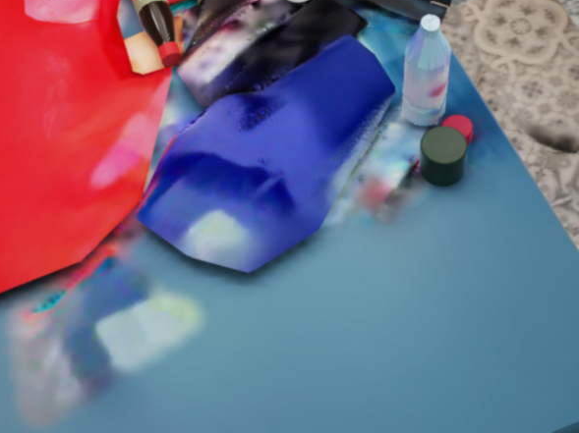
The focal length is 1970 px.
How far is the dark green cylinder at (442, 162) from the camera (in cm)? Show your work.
Physical size ~ 8.7 cm
Edges: (442, 186), (444, 125)
Size in the image = sqrt((444 - 442)**2 + (186 - 125)**2) = 61 px
Depth = focal length * physical size / size in the image = 1970 * 8.7 / 61 = 281.0 cm
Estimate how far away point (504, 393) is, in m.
2.623
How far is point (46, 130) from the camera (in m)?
2.851
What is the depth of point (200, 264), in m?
2.765
